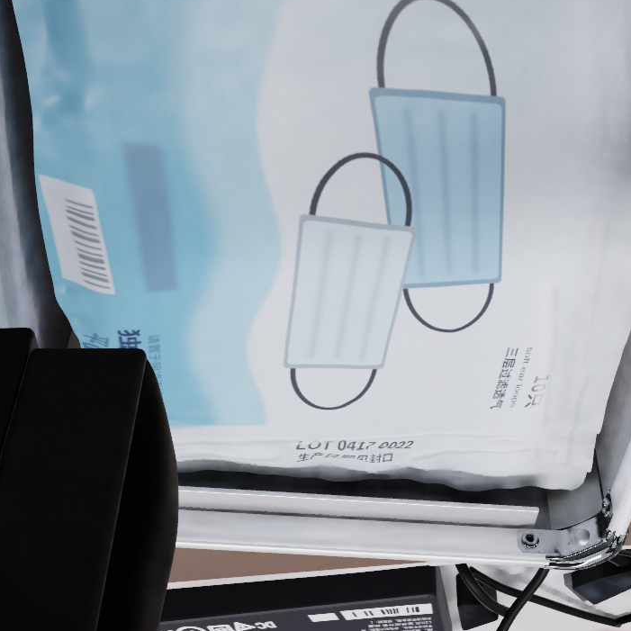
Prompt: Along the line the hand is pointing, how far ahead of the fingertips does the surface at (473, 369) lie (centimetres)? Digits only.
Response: 10.1

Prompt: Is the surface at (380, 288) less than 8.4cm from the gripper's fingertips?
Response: no

